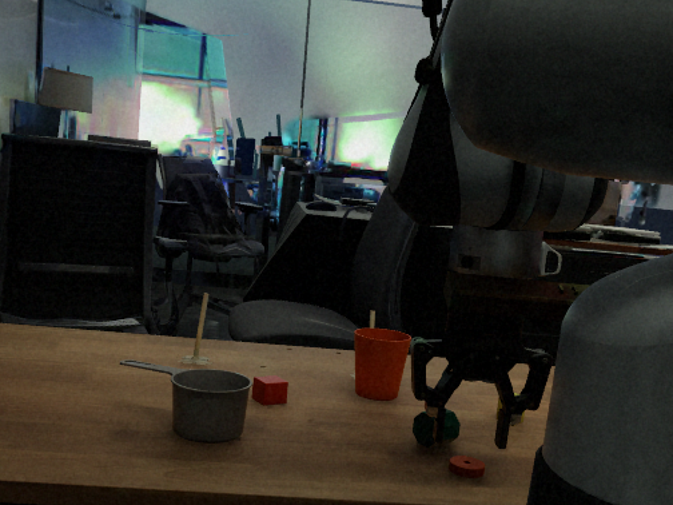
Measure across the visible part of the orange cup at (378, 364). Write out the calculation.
Actual size ≈ 6.5 cm
Opposite edges: (355, 364), (404, 364)
Apparent size = 404 - 355 = 49 px
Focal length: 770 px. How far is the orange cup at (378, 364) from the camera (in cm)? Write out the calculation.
Depth = focal length · actual size / apparent size = 770 · 6.5 / 49 = 102.1 cm
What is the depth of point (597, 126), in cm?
31.8
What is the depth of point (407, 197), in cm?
62.5
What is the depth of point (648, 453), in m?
0.321
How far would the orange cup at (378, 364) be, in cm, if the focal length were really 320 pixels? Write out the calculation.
Depth = focal length · actual size / apparent size = 320 · 6.5 / 49 = 42.4 cm
